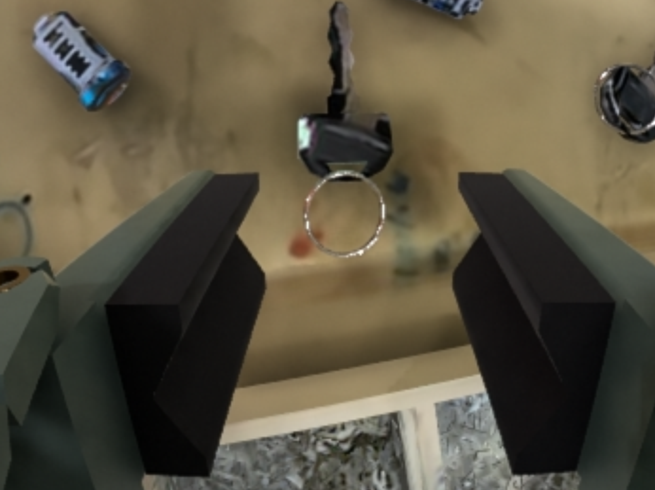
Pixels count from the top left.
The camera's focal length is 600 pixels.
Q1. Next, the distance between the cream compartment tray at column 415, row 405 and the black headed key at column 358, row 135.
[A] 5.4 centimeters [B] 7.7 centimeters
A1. [B]

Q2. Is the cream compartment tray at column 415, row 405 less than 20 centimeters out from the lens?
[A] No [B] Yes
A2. [B]

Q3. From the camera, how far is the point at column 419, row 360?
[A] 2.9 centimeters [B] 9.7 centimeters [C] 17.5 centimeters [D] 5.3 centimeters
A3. [C]

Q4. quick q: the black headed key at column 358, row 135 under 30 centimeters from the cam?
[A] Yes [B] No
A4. [A]

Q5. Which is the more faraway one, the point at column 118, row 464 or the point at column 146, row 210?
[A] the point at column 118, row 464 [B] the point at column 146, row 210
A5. [B]

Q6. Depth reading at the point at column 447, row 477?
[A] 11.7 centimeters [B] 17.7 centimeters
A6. [B]

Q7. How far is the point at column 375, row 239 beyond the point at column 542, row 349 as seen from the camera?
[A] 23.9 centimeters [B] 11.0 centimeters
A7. [B]

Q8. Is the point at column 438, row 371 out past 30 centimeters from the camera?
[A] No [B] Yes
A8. [A]

